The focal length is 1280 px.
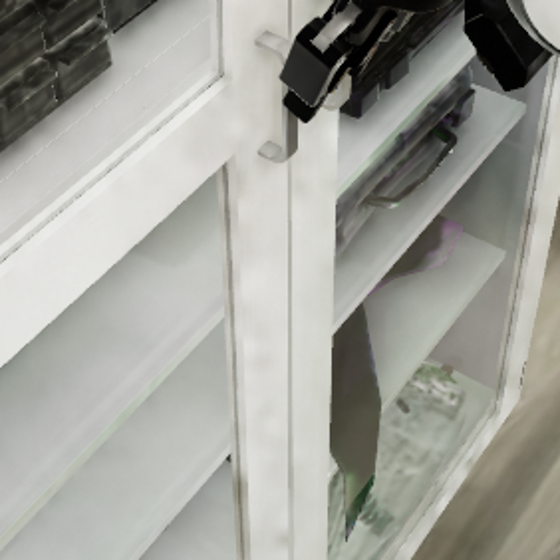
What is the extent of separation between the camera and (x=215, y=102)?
0.809 meters

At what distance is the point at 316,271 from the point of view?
1.065 metres

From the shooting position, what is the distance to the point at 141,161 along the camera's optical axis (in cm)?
76.6

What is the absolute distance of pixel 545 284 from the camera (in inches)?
90.98

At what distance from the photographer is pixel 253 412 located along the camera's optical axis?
3.540 ft

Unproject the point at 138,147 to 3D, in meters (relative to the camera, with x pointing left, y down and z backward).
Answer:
(0.085, -0.079, -0.770)

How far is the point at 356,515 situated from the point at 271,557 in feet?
0.621

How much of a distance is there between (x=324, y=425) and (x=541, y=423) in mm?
942

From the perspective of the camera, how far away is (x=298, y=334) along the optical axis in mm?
1092

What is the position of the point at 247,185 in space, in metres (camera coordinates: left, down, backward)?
(0.023, -0.066, -0.895)

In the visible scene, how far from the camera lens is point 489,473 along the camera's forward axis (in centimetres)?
203.5

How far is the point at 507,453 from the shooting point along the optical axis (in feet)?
6.761

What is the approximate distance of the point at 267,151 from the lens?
88.4 centimetres

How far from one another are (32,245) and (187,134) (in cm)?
13.6

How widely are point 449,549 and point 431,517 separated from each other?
19.1 centimetres

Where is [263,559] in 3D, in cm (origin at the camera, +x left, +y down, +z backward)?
(1.6, 27.0, -125.9)
